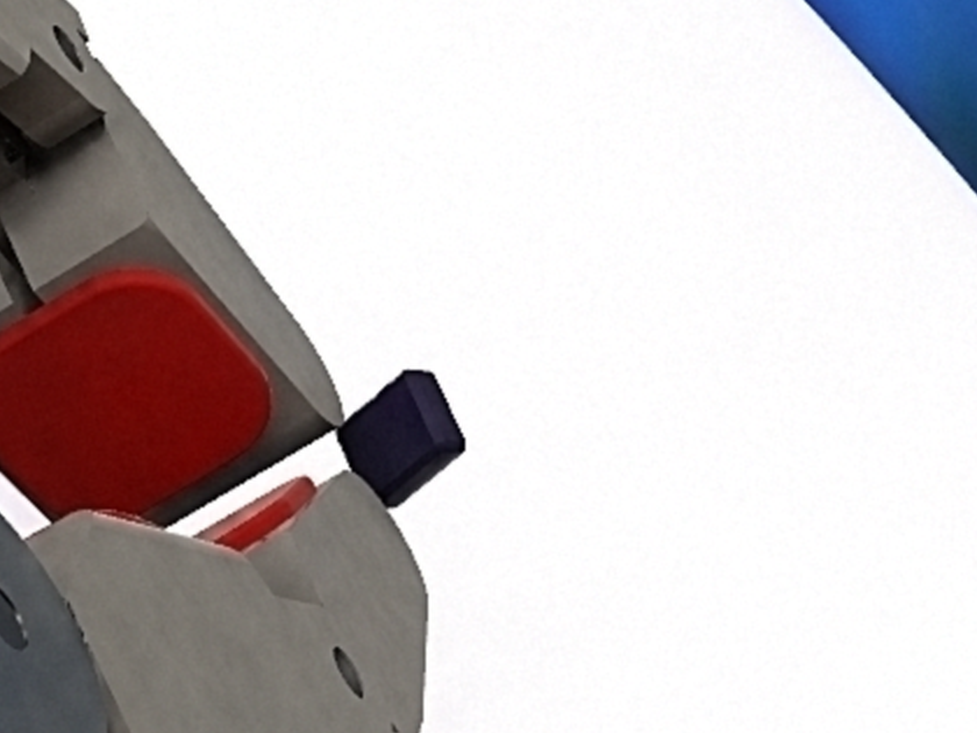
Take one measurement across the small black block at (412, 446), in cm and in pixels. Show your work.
Real span ≈ 1.2 cm
Opposite edges: (372, 397), (437, 475)
Apparent span = √((437 - 372)² + (475 - 397)²) = 102 px
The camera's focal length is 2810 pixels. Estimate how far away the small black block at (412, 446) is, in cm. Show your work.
Distance = focal length · real span / apparent span = 2810 · 1.2 / 102 = 33.1 cm
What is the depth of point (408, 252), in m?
0.461
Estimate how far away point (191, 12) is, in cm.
48.6
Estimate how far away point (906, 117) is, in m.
0.489
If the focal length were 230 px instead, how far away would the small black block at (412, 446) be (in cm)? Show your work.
Distance = focal length · real span / apparent span = 230 · 1.2 / 102 = 2.7 cm
